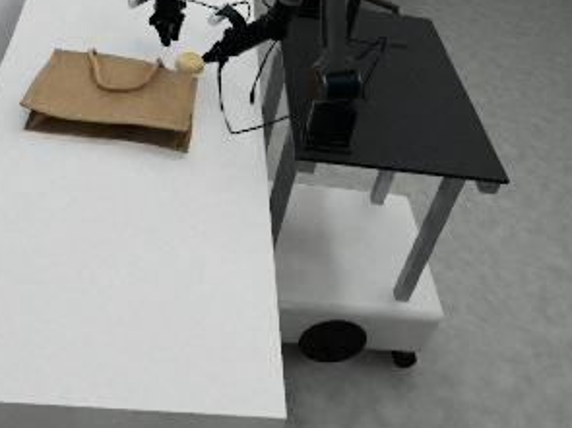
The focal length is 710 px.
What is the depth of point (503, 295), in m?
2.48
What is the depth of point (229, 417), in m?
1.11
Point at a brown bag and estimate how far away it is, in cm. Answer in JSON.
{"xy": [105, 105], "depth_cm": 159.7}
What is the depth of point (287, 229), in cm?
217.4
